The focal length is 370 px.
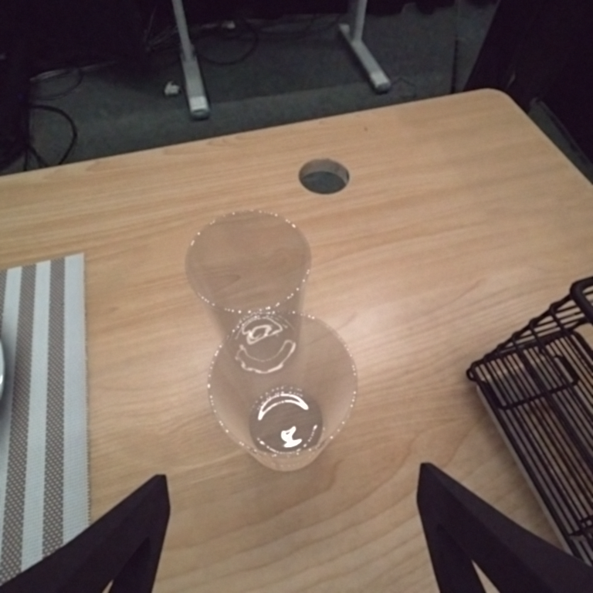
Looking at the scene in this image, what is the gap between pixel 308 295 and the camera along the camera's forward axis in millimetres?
298

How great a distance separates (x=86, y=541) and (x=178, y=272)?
253 mm

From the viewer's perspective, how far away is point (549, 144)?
391 millimetres

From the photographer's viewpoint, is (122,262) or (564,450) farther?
(122,262)

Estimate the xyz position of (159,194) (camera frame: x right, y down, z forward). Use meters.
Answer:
(-0.130, -0.097, 0.349)

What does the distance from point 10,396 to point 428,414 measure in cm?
28.7

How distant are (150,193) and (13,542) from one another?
277mm

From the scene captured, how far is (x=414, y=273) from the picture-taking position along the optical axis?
1.014 ft

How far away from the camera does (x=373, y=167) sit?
1.214 feet

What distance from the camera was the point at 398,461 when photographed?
0.782ft

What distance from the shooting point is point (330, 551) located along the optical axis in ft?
0.703

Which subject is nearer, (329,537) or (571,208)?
(329,537)

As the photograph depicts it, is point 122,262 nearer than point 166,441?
No

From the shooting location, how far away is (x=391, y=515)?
0.734 feet

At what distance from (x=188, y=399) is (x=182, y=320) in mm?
62

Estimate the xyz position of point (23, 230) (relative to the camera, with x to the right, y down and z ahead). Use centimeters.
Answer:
(-24.1, -5.8, 32.6)

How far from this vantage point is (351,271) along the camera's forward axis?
30.9 cm

